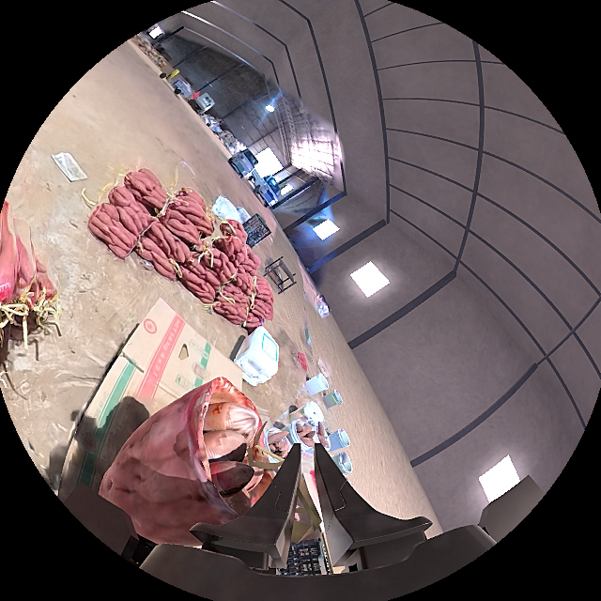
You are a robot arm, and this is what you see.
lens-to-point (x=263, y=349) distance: 130.5 cm
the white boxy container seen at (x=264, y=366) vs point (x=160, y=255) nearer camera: Point (x=160, y=255)
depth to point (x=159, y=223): 100.0 cm
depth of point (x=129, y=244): 85.1 cm
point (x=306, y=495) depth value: 8.7 cm
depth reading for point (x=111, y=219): 72.9 cm
